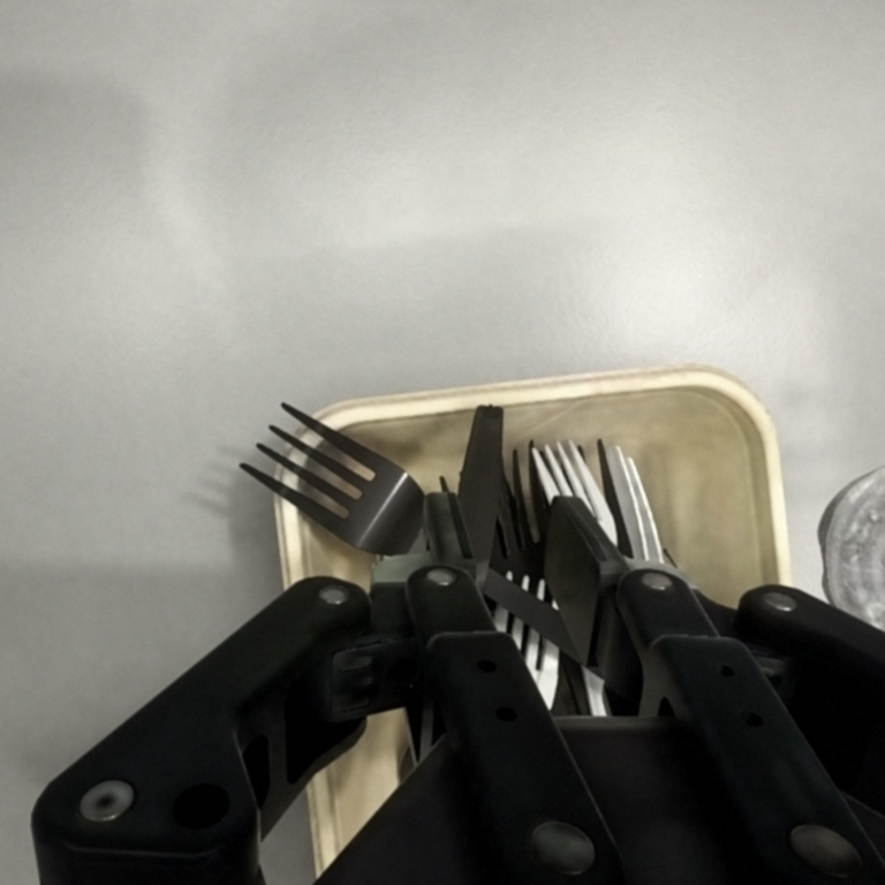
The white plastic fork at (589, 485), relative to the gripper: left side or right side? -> Right.
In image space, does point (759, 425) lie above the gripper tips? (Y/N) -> Y.
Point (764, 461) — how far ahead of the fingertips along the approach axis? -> 1.8 inches.
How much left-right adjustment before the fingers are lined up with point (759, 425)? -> Right by 3.3 inches.
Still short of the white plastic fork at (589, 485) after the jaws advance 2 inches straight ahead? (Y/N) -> Y.
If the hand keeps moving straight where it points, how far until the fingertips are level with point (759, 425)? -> 1.9 inches.
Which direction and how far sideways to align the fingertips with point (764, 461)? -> Right by 3.4 inches.
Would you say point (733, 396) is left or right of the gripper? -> Right.
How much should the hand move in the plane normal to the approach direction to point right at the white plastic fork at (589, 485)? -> Right by 1.7 inches, down by 0.7 inches.
